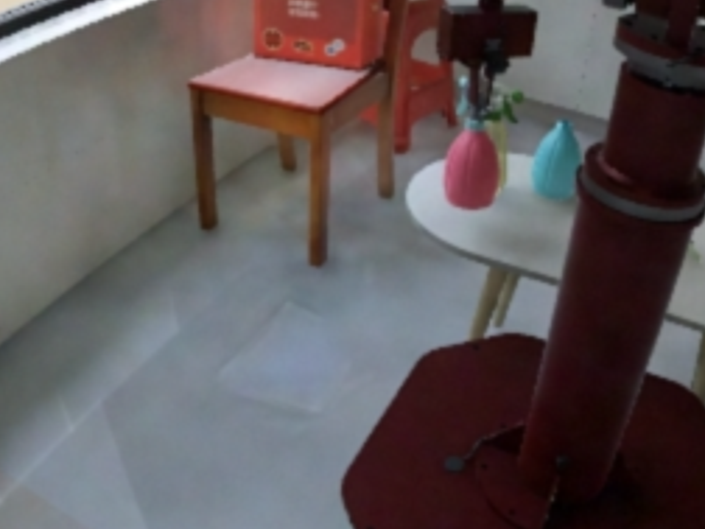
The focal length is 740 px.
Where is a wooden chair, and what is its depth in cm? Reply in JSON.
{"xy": [239, 99], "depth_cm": 159.7}
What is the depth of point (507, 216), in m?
1.253
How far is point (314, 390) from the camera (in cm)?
145.9
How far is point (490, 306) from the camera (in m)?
1.300
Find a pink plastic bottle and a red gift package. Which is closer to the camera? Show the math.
Pink plastic bottle: at (482, 169), depth: about 112.1 cm
Red gift package: at (345, 37), depth: about 166.2 cm
Compare the depths: 112.1 < 166.2
Answer: pink plastic bottle
